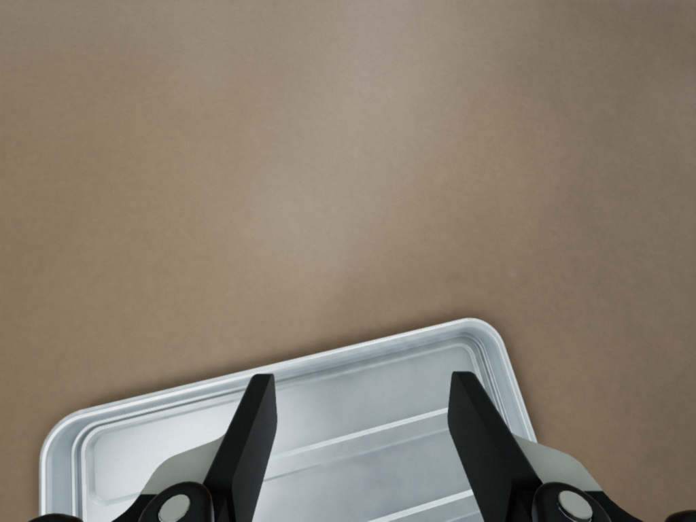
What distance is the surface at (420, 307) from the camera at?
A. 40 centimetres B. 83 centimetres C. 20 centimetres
C.
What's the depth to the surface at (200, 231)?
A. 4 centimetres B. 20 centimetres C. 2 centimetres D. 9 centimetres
B.
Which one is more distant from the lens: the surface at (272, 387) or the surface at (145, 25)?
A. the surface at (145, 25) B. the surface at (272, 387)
A.
